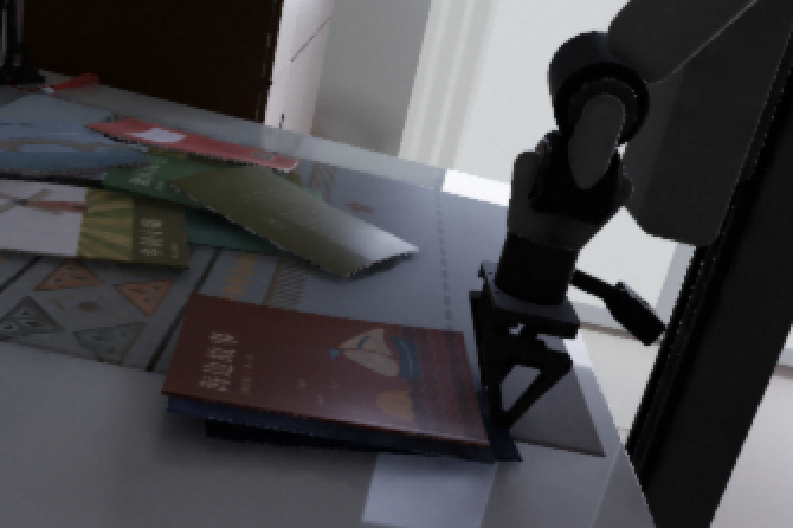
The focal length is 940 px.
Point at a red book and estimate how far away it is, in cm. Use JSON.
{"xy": [256, 375], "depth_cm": 67.1}
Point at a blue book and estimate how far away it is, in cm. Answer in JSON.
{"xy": [176, 403], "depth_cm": 60.4}
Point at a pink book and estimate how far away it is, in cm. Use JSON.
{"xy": [204, 147], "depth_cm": 120.7}
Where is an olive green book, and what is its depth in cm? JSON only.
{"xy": [237, 197], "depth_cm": 100.3}
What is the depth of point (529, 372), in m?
0.851
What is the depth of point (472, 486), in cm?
65.1
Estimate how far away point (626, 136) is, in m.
0.632
